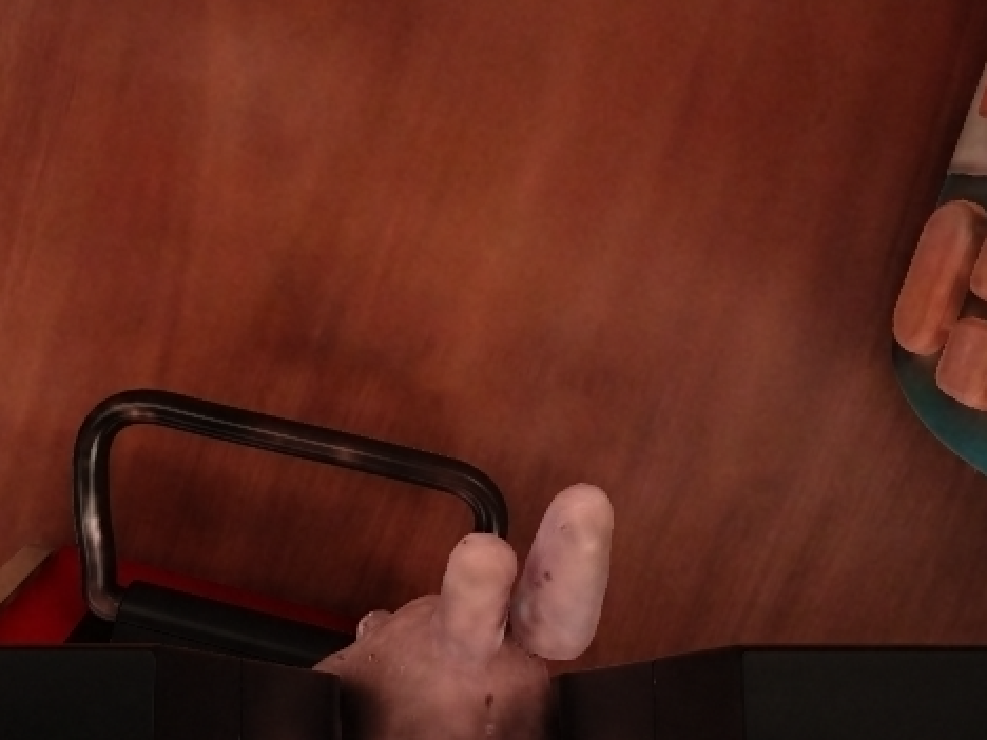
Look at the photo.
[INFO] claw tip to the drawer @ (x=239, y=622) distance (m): 0.09
